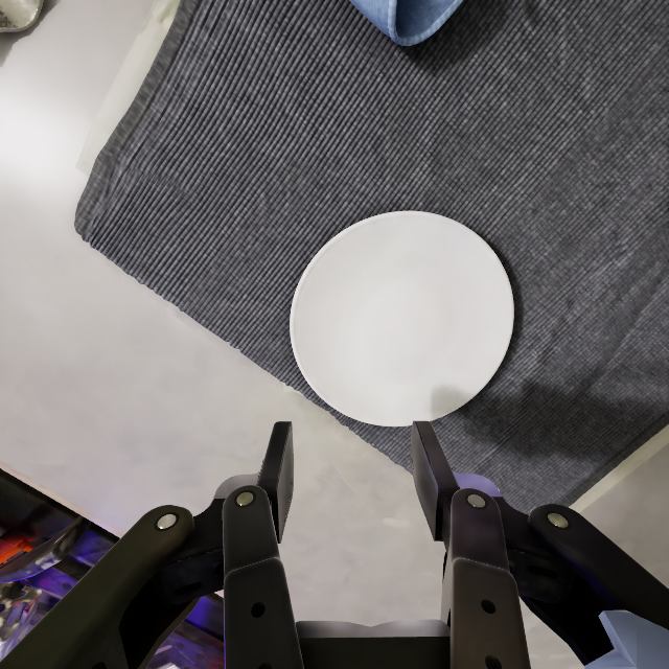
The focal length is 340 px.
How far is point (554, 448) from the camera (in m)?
0.256
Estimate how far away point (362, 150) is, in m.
0.194
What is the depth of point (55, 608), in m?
0.066
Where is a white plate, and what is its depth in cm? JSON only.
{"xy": [427, 277], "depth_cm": 21.1}
